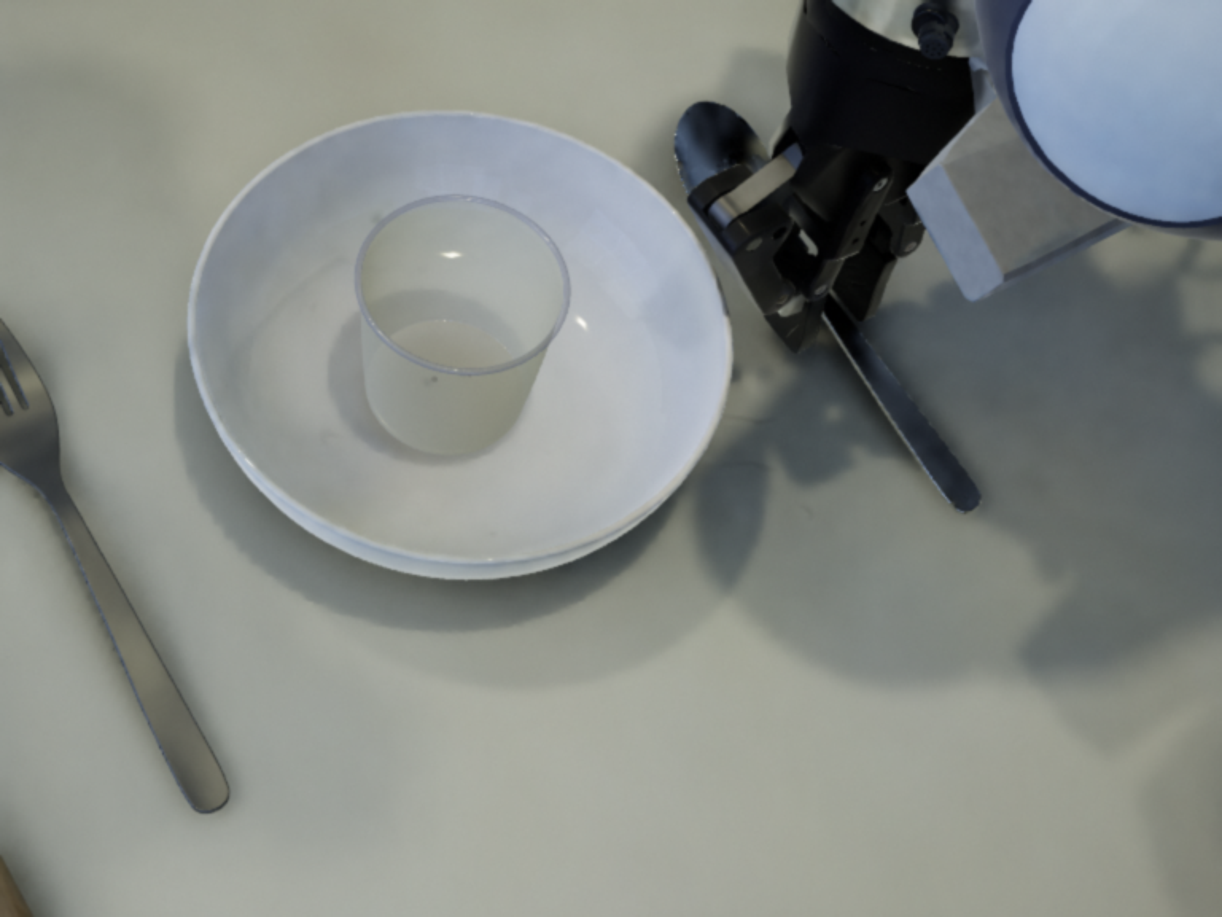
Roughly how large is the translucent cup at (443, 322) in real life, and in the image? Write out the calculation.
Real size ≈ 8.6 cm
Endpoints: (391, 434), (500, 204)
Apparent size = √((500 - 391)² + (434 - 204)²) = 255 px
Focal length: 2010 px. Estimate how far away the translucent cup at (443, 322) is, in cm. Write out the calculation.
Distance = focal length · real size / apparent size = 2010 · 8.6 / 255 = 67.8 cm
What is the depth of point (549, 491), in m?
0.69
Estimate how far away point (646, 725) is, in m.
0.66
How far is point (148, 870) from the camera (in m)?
0.61
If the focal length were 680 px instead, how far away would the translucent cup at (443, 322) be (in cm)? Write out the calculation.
Distance = focal length · real size / apparent size = 680 · 8.6 / 255 = 22.9 cm
